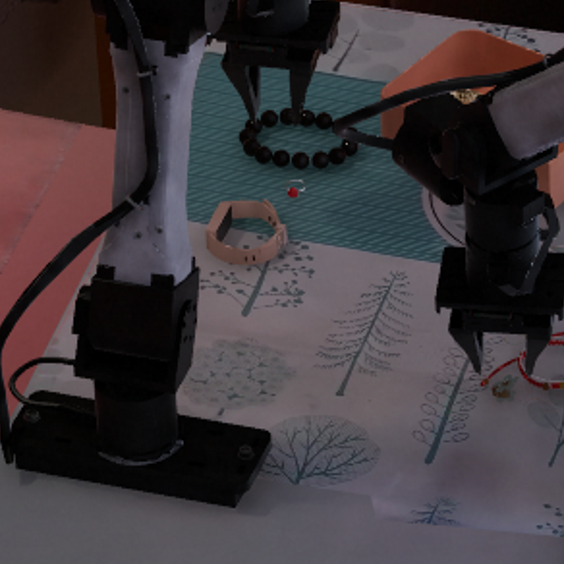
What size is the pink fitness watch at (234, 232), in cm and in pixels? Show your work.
Physical size ≈ 6.7 cm
Opposite edges: (205, 234), (285, 230)
Size in the image = sqrt((285 - 205)^2 + (234 - 230)^2) = 80 px
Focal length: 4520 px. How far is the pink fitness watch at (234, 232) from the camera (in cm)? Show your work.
Depth = focal length * physical size / size in the image = 4520 * 6.7 / 80 = 378.6 cm
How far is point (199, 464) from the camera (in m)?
3.484
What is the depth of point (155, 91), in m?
3.382
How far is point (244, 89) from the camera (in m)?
3.708
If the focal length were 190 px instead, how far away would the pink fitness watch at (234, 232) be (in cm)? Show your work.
Depth = focal length * physical size / size in the image = 190 * 6.7 / 80 = 15.9 cm
